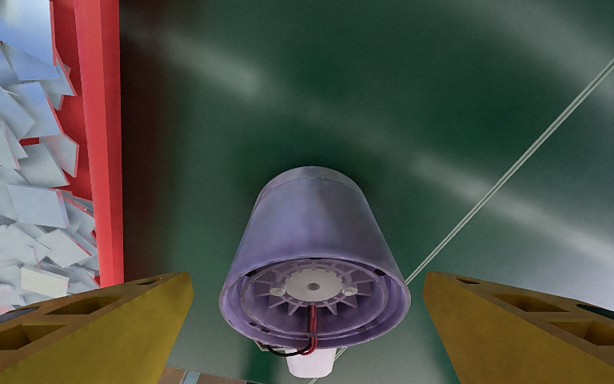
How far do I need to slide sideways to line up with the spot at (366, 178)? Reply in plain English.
3.3 centimeters right, approximately.
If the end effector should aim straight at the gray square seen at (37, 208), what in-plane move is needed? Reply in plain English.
Move 13.7 centimeters left and 2.2 centimeters up to align with the gray square seen at (37, 208).
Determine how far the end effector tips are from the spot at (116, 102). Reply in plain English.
That's about 9.9 centimeters.
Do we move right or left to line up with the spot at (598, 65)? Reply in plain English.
It's right for the spot at (598, 65).
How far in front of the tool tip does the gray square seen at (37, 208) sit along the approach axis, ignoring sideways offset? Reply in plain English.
The gray square seen at (37, 208): 2.4 centimeters.
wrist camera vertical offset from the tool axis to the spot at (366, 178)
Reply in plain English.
Moving 3.4 centimeters up aligns it.
